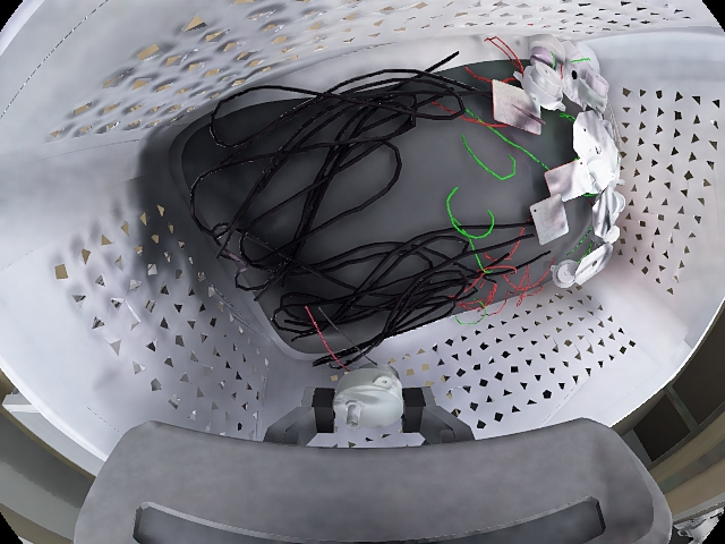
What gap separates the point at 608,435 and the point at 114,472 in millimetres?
182

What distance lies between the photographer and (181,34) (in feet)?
0.236

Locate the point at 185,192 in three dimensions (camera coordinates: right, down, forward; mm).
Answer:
(-161, -72, 233)

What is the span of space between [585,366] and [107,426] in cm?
42.0

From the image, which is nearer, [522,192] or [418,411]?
[418,411]

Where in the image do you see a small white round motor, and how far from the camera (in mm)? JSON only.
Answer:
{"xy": [374, 399], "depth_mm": 131}

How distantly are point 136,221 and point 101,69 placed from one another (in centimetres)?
14.3

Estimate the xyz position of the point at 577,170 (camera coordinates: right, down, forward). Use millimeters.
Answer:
(177, -84, 193)

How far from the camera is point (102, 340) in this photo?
5.03 inches

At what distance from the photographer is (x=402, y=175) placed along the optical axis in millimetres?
224

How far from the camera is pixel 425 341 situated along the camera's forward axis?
0.355 m

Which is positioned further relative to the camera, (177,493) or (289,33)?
(289,33)

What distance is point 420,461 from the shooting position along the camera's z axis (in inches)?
3.30

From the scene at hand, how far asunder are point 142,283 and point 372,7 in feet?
0.734

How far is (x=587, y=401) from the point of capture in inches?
9.00

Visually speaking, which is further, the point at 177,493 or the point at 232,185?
the point at 232,185

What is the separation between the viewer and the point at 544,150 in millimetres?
214

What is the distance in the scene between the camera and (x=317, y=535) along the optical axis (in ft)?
0.191
